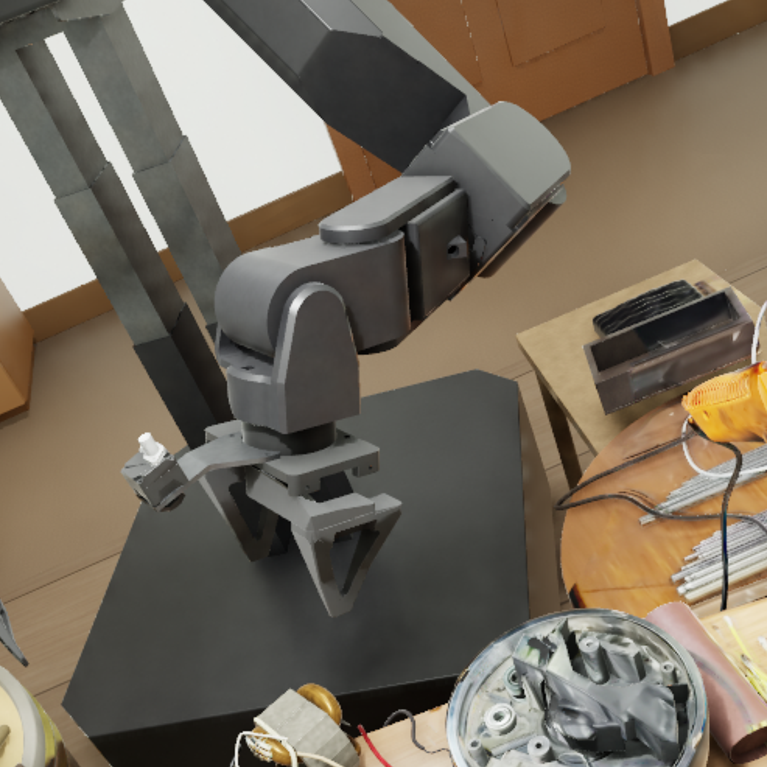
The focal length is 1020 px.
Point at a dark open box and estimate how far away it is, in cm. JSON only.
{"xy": [710, 346], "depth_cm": 105.5}
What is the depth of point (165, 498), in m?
0.567
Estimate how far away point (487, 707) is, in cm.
62.0
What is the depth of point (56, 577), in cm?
197.0
